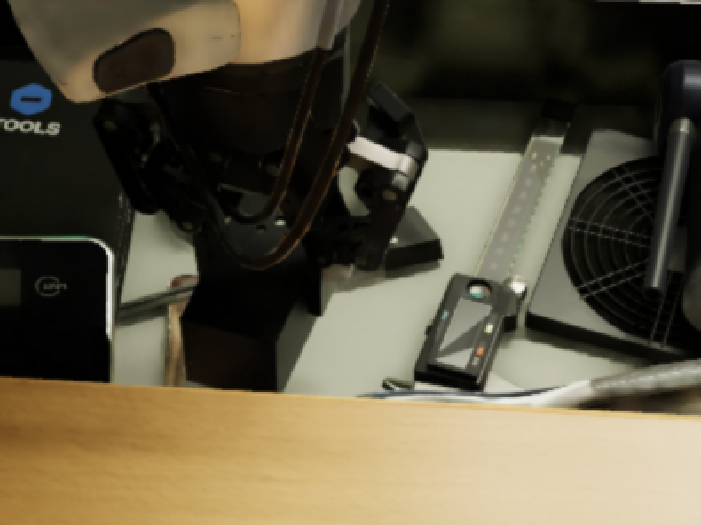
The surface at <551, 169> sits 38.5 inches from the camera.
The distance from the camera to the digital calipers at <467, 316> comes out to 35.6 inches.
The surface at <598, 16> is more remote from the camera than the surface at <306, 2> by 11.3 inches.
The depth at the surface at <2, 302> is 34.6 inches.
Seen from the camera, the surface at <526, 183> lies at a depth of 38.2 inches.
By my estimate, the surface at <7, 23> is 39.7 inches from the camera.
